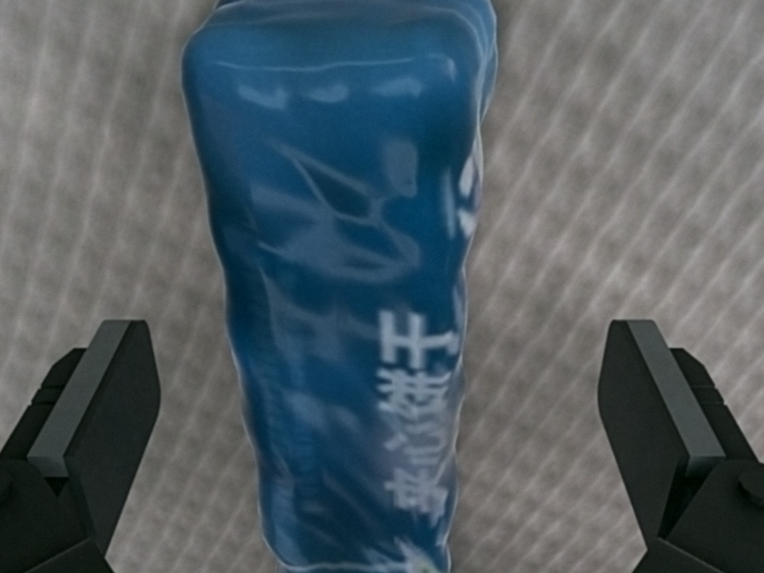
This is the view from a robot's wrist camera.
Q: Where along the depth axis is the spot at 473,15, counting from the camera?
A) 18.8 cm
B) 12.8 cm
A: B) 12.8 cm
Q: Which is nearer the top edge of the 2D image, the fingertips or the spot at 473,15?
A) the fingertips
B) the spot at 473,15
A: B) the spot at 473,15
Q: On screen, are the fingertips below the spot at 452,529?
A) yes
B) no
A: B) no
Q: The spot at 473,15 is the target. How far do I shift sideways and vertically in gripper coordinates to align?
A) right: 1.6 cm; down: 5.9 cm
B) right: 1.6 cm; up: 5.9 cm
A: B) right: 1.6 cm; up: 5.9 cm
